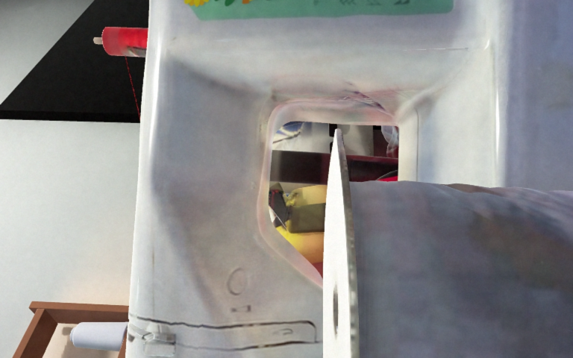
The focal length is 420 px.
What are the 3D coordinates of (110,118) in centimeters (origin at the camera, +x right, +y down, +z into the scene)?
(-60.3, -20.6, 144.2)

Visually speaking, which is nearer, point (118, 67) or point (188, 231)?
point (188, 231)

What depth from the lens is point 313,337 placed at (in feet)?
0.91

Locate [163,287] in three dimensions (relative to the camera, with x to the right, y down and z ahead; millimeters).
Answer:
(-76, 67, 259)

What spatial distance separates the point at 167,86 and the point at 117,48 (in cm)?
15.2

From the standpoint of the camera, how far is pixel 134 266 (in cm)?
27.7

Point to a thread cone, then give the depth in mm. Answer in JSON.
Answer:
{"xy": [107, 336], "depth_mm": 814}

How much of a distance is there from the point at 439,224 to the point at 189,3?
8.73 inches

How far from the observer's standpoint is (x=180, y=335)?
25.6cm

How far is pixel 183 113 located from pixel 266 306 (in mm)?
137

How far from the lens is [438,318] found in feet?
0.35

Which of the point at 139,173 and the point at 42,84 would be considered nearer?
the point at 139,173

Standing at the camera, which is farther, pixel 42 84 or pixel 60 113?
pixel 42 84

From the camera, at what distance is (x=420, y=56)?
0.819 feet

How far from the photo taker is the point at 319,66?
0.27 metres

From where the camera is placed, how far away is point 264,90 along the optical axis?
11.44 inches

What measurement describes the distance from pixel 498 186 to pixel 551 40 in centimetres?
8.0

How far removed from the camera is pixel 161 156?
0.27 meters
